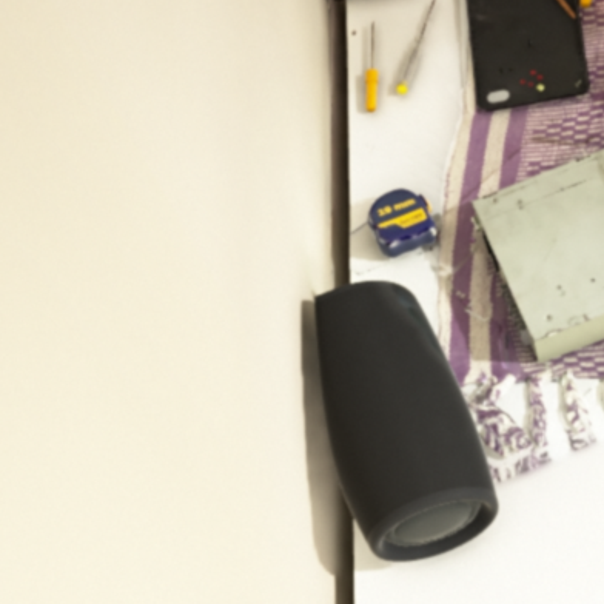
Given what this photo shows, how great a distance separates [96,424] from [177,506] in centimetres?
12.4

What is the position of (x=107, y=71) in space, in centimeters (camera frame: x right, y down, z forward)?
(-11.6, -13.7, 75.5)

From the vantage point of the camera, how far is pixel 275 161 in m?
1.133

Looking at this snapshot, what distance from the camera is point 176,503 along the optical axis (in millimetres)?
766

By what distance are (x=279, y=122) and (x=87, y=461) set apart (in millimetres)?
587

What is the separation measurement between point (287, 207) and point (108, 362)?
48.7 centimetres

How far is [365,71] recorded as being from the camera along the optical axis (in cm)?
140.2

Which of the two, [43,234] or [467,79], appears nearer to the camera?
[43,234]

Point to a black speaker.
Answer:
[381,379]

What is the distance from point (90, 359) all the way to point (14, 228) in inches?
3.76

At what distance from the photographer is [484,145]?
1320 millimetres

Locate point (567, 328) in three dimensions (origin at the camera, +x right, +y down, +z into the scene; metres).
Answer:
(0.246, 0.025, 1.136)

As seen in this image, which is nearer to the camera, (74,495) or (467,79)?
(74,495)

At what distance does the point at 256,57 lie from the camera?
1117 millimetres

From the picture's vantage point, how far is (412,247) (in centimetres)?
126.9

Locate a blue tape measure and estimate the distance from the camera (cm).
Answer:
(395, 222), 126.5 cm

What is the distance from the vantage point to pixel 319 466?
1.146 m

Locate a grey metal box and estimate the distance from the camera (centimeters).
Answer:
(569, 247), 117.6 centimeters

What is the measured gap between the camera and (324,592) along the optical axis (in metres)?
1.099

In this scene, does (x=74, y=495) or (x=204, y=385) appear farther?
(x=204, y=385)

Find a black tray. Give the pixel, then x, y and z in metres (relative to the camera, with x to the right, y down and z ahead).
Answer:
[504,31], at (0.225, -0.299, 1.385)
